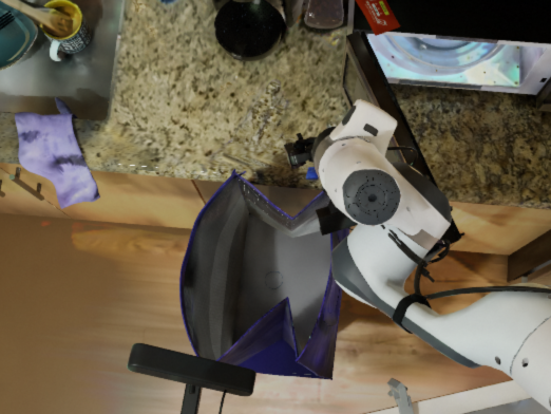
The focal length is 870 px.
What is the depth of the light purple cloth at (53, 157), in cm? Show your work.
True size ≈ 17.7 cm
Endpoints: (41, 115), (67, 205)
Size in the image = √((67 - 41)² + (205 - 115)²) = 94 px
Distance from the camera = focal length · true size / size in the image = 870 · 17.7 / 94 = 163.8 cm
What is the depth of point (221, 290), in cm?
167.5
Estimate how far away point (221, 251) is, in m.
1.659
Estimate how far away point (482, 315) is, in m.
0.998
